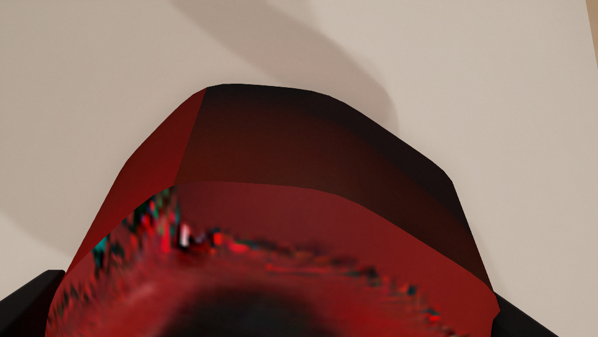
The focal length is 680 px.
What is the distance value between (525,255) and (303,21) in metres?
0.070

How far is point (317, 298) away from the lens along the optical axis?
80 millimetres

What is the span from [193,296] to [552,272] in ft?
0.313

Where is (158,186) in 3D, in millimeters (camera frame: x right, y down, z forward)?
(-17, 2, 81)

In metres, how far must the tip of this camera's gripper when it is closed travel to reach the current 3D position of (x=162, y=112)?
0.037

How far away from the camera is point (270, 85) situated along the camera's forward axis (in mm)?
120

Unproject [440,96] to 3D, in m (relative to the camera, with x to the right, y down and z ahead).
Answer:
(0.026, -0.013, 0.123)

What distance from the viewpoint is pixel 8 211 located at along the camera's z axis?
0.428 feet

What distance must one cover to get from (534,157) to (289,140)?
0.062 m

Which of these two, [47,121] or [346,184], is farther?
[47,121]

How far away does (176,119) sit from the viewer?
0.327 ft

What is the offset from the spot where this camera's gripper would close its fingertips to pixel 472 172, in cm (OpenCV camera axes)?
(4.1, -2.1, 1.7)

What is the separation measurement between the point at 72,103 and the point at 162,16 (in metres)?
0.023

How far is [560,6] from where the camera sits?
115 mm

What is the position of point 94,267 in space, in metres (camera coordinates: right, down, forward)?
(-0.025, 0.012, 0.082)

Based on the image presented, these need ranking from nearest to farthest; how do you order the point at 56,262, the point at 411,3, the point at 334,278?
1. the point at 334,278
2. the point at 411,3
3. the point at 56,262

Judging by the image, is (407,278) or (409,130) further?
(409,130)

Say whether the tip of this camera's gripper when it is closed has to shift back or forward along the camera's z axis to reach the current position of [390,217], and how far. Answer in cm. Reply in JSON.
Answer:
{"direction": "back", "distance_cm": 3.0}

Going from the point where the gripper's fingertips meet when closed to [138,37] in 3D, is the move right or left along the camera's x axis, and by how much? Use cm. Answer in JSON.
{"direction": "left", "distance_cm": 2.0}

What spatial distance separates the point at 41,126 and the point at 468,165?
80 mm

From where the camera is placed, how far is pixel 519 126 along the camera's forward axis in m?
0.127

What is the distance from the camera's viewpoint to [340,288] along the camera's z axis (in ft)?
0.261

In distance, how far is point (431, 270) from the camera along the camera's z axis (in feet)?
0.276

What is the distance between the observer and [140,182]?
0.289 feet

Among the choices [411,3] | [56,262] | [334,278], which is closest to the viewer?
[334,278]

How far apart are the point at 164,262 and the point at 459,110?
6.9 cm

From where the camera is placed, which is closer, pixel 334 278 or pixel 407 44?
pixel 334 278
